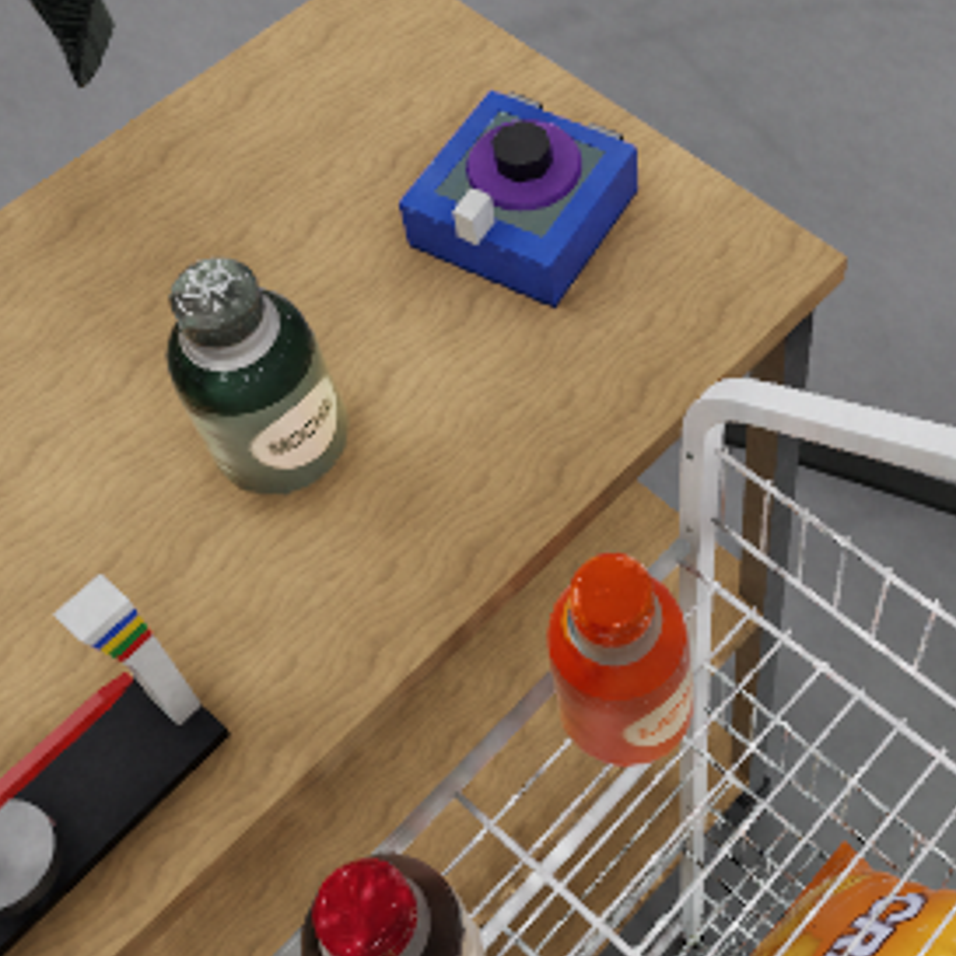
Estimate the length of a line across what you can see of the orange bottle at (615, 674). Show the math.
Physical size: about 6.4 cm
Opposite edges: (553, 679), (693, 668)
Size in pixels = sqrt((693 - 553)^2 + (679 - 668)^2) = 140 px
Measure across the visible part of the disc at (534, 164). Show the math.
Physical size: about 6.2 cm
Opposite edges: (465, 164), (581, 164)
Size in pixels = 581 - 465 = 116 px
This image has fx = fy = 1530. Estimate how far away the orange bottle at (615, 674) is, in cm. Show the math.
Depth = focal length * physical size / size in pixels = 1530 * 6.4 / 140 = 69.9 cm
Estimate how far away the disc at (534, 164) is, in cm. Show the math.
Depth = focal length * physical size / size in pixels = 1530 * 6.2 / 116 = 81.8 cm
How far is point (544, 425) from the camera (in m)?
0.780
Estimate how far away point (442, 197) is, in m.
0.819
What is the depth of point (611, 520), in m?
1.212
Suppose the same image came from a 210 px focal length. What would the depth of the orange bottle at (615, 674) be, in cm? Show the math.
Depth = focal length * physical size / size in pixels = 210 * 6.4 / 140 = 9.6 cm
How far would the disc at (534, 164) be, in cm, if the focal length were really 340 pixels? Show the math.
Depth = focal length * physical size / size in pixels = 340 * 6.2 / 116 = 18.2 cm
